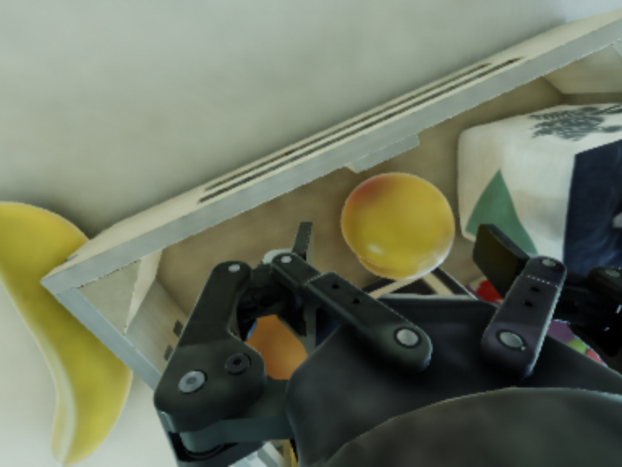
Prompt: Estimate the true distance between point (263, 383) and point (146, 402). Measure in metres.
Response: Straight line: 0.204 metres.

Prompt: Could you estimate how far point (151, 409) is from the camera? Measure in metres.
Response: Point (151, 409) sits about 0.228 metres away.

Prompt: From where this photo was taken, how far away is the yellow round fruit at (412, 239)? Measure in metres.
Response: 0.138 metres or so.

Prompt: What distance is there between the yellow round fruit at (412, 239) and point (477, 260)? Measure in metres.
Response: About 0.043 metres, straight-line.

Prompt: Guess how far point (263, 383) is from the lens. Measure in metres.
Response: Close to 0.074 metres.

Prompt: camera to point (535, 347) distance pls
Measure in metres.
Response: Approximately 0.068 metres.

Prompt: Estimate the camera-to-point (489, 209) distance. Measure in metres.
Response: Point (489, 209) sits about 0.171 metres away.

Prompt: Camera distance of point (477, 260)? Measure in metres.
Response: I'd say 0.151 metres.

